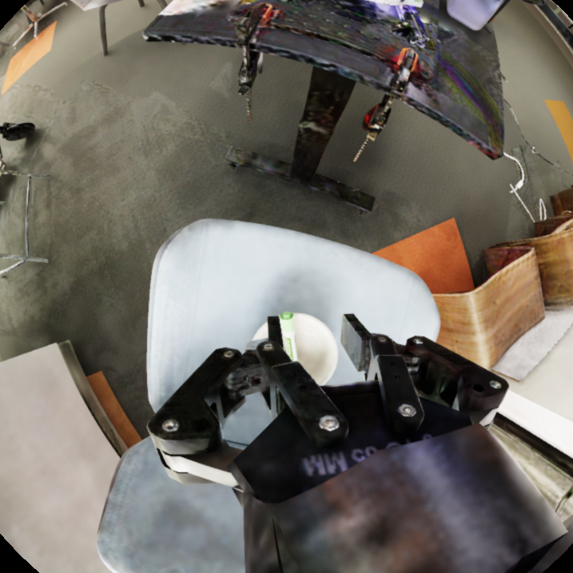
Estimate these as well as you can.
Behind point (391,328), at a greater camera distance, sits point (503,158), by 25.2 inches.
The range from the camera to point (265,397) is 4.6 inches.
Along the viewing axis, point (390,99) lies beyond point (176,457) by 7.7 inches.
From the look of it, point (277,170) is 36.9 inches from the camera.
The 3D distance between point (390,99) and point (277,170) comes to 28.4 inches.
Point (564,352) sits 20.7 inches from the camera.
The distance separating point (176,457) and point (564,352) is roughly 43.3 inches.
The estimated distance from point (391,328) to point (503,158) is 60.1 inches.
